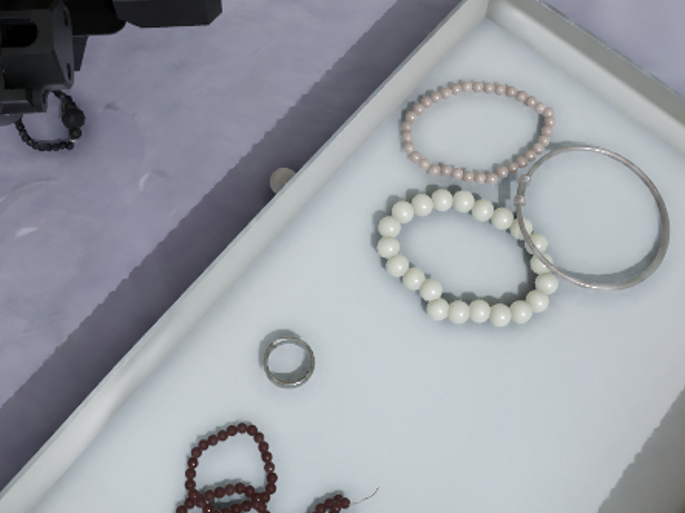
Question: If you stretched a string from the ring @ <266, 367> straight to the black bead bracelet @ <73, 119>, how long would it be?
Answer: The distance is about 14.8 cm.

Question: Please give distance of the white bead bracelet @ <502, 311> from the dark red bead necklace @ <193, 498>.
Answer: My estimate is 15.2 cm.

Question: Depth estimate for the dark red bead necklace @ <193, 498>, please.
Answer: The dark red bead necklace @ <193, 498> sits about 40.1 cm away.

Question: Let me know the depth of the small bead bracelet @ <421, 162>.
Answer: Maybe 45.4 cm.

